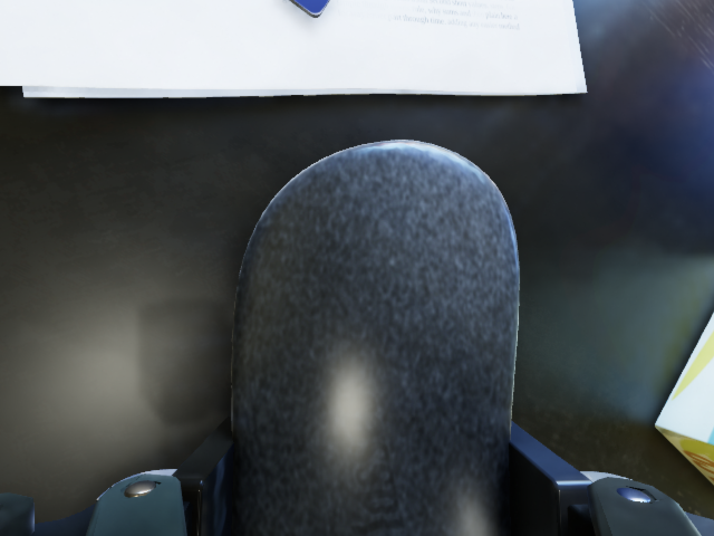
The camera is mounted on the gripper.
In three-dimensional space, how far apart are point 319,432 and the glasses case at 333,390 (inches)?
0.4 inches
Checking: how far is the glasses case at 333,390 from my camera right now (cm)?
8.0 centimetres
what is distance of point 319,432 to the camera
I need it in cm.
7.9 centimetres
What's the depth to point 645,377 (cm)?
18.3 centimetres
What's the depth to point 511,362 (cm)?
8.7 centimetres
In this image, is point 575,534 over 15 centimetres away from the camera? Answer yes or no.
no
